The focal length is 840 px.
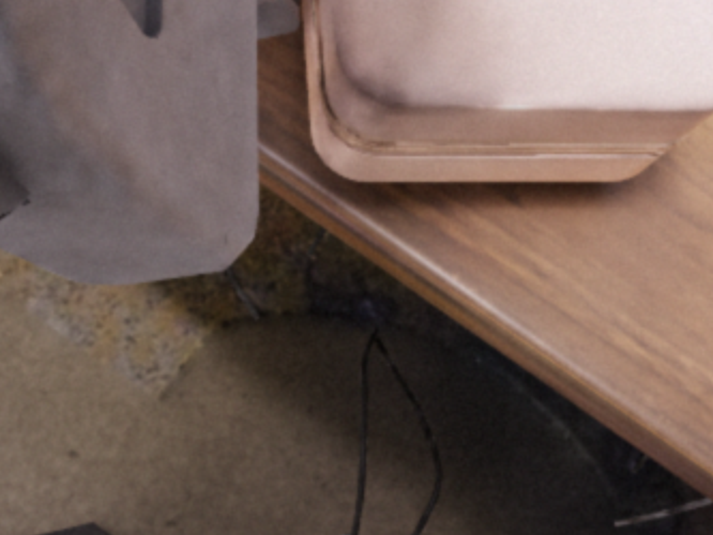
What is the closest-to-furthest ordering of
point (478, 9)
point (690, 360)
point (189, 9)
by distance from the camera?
point (189, 9)
point (478, 9)
point (690, 360)

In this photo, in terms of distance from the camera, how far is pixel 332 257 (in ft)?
3.74

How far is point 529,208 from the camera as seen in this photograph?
0.807 feet

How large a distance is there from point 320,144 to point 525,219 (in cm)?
6.9

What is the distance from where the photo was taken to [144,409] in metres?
1.07

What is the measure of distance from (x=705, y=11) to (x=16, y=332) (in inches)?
40.51

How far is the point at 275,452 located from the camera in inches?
42.12

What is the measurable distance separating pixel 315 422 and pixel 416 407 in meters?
0.38

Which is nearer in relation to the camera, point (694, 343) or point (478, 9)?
point (478, 9)

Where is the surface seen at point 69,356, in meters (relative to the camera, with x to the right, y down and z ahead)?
(-0.366, 0.113, 1.075)

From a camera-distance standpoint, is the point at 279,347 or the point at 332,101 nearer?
the point at 332,101

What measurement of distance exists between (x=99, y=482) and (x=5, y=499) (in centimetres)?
11.1

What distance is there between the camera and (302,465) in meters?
1.07

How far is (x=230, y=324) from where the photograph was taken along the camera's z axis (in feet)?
3.62

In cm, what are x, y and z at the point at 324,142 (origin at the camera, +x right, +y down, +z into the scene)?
(-0.8, -3.1, 20.9)

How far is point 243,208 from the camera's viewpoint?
0.15 m

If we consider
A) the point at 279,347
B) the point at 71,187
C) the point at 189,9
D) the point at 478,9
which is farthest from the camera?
the point at 279,347

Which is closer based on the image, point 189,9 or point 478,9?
point 189,9

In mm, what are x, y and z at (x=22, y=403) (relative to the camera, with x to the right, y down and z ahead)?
(-417, 170, 1056)

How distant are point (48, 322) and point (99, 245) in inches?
39.95

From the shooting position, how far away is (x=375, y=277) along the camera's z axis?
1138 mm

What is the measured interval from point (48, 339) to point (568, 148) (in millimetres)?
987

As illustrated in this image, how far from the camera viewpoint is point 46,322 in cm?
108.3
